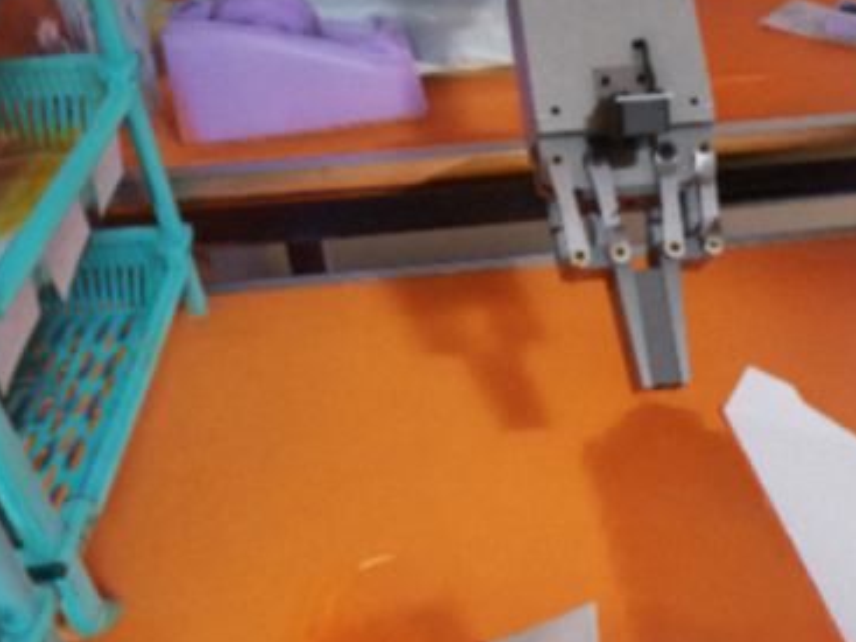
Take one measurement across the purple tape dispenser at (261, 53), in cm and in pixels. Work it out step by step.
Real span ≈ 18.7 cm
Endpoints: (168, 67), (405, 34)
Span in pixels = √((405 - 168)² + (67 - 34)²) = 239 px
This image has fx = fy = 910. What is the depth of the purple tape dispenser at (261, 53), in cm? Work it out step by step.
Depth = focal length × real span / span in pixels = 910 × 18.7 / 239 = 71.2 cm
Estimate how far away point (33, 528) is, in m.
0.42
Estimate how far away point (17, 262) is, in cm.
41.6
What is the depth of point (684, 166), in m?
0.45
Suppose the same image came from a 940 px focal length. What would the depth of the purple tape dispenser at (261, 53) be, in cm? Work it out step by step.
Depth = focal length × real span / span in pixels = 940 × 18.7 / 239 = 73.5 cm
